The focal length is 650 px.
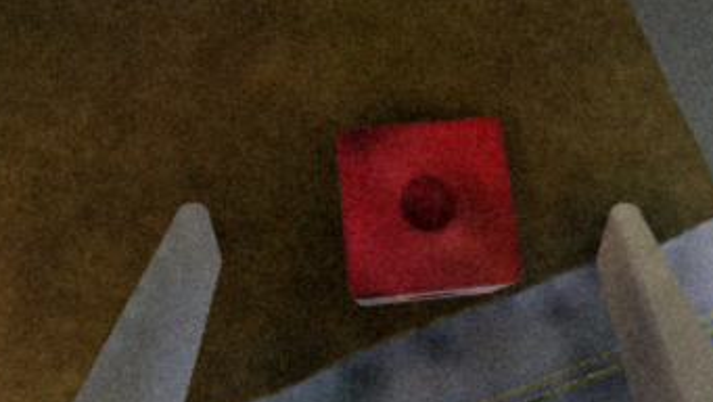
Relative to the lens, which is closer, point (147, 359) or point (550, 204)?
point (147, 359)

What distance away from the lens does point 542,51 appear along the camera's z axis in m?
0.17

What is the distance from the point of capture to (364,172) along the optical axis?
5.12 inches

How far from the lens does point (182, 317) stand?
0.386 ft

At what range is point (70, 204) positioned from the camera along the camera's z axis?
0.549ft

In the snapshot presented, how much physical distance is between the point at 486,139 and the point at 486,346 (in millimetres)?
55

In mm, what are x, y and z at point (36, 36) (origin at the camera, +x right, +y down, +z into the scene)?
(-83, -43, 177)

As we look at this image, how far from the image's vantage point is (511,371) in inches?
6.16

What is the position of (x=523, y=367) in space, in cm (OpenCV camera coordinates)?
(4.0, 4.0, 15.7)

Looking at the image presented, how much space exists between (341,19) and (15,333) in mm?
110

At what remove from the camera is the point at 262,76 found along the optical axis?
0.564 feet

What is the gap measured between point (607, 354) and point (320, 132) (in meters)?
0.09

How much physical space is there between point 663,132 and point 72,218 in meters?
0.15

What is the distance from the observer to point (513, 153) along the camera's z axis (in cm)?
16.5

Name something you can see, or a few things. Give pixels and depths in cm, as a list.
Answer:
- red block [458, 197]: 12.8 cm

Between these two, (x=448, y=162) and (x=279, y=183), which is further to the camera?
(x=279, y=183)

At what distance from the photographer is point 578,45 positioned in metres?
0.17

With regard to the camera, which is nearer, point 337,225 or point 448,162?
point 448,162
